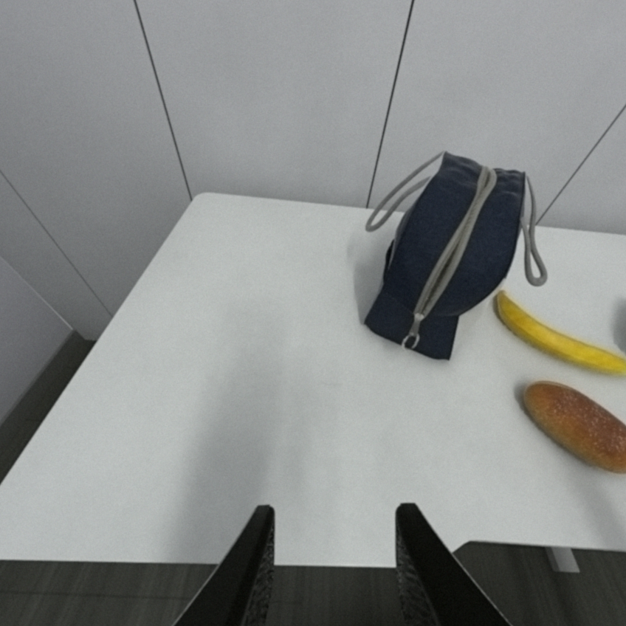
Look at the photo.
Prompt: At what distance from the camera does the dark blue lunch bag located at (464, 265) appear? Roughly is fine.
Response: Maybe 0.27 metres.

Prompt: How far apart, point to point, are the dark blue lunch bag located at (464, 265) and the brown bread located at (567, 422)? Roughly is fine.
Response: Around 0.22 metres, point to point.

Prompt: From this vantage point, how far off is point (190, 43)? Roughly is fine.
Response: Close to 0.45 metres.

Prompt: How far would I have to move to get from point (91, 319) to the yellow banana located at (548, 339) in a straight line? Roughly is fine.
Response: 1.39 metres or so.

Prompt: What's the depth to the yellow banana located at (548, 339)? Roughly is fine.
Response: About 0.39 metres from the camera.

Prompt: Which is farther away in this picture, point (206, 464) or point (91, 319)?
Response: The farther one is point (91, 319).

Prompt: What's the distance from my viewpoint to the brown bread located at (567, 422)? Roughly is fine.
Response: Maybe 0.31 metres.

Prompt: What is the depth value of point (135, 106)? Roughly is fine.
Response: Somewhere near 0.53 metres.

